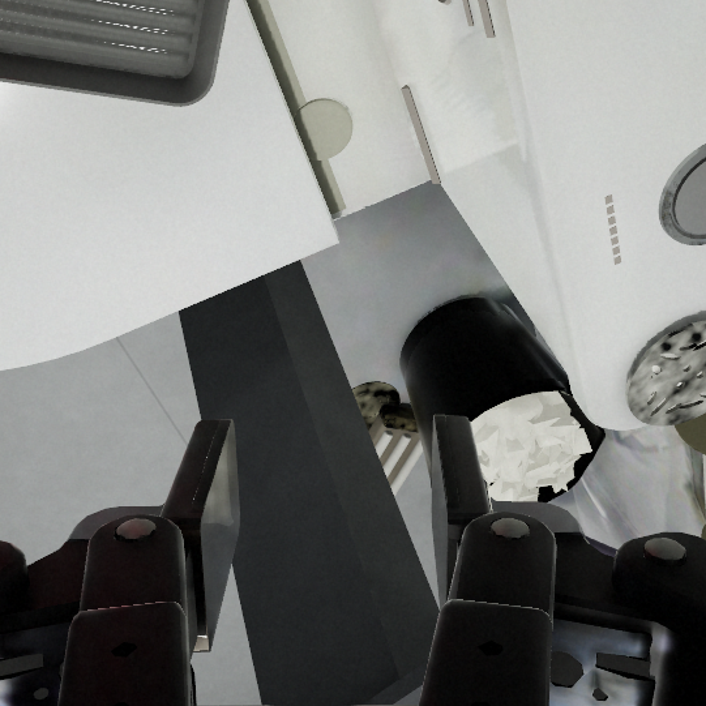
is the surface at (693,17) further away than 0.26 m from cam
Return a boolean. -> true
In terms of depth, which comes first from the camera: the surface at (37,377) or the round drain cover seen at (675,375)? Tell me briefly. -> Going with the round drain cover seen at (675,375).
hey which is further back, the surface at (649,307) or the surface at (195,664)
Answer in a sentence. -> My answer is the surface at (195,664).
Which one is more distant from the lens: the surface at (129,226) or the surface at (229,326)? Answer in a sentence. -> That would be the surface at (229,326).
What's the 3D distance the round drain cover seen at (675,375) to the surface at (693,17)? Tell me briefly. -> approx 0.223 m
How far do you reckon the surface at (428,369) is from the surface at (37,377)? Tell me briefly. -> Around 0.573 m, point to point.
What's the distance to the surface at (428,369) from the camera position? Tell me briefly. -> Somewhere near 1.451 m.
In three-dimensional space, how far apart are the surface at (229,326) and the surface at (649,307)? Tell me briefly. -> About 0.538 m.
